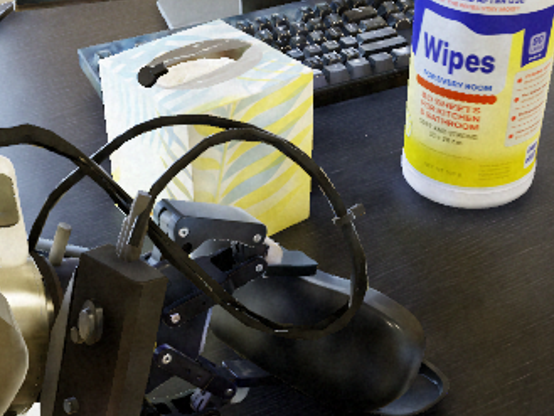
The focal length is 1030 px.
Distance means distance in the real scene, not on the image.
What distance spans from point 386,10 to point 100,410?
68.0 cm

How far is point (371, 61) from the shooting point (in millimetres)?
971

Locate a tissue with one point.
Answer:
(182, 73)

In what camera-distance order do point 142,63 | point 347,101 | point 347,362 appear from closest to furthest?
point 347,362
point 142,63
point 347,101

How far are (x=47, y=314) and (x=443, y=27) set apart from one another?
15.28 inches

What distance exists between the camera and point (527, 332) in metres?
0.699

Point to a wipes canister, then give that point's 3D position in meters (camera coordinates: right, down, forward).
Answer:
(458,66), at (0.132, -0.102, 0.754)

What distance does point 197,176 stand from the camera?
713mm

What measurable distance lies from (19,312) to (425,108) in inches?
16.11

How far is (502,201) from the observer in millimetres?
817

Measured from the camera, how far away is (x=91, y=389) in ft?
1.483

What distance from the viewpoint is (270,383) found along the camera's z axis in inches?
24.35

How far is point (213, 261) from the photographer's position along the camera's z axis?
586 mm

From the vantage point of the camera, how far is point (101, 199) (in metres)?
0.838

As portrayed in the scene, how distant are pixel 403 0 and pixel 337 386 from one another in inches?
22.34

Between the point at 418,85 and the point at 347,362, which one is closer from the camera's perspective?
the point at 347,362

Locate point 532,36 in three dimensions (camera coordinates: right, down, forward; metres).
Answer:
(0.181, -0.121, 0.740)

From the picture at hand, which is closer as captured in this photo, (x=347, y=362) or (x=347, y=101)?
(x=347, y=362)

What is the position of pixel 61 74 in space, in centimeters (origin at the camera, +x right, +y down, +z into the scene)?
(-21.2, -13.0, 101.9)
